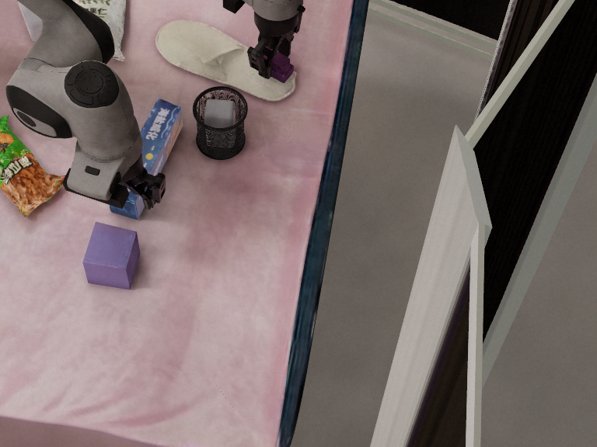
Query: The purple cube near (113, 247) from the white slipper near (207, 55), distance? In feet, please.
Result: That's roughly 1.4 feet.
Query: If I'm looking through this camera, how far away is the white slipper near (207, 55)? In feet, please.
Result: Depth: 6.7 feet.
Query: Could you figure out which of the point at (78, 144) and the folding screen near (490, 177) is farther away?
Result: The point at (78, 144), it's more distant.
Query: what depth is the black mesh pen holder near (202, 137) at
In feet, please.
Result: Around 6.4 feet.
